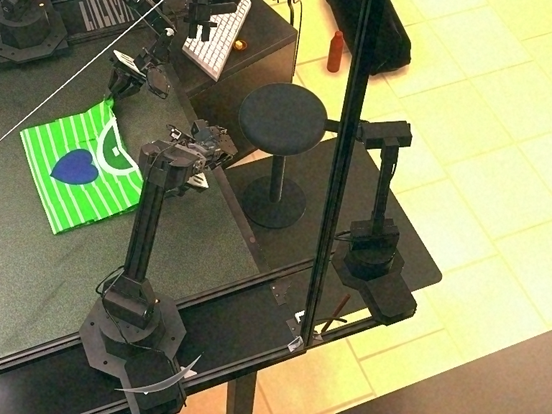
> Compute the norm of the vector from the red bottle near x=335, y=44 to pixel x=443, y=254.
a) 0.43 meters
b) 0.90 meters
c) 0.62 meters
b
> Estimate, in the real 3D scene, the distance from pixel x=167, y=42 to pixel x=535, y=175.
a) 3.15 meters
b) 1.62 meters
b
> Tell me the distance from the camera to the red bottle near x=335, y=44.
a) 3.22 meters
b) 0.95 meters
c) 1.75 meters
a
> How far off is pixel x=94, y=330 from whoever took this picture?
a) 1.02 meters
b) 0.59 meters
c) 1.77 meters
c
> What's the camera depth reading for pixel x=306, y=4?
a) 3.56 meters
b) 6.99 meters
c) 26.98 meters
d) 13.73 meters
a
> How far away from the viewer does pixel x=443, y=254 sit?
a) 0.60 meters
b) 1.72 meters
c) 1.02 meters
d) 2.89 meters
d
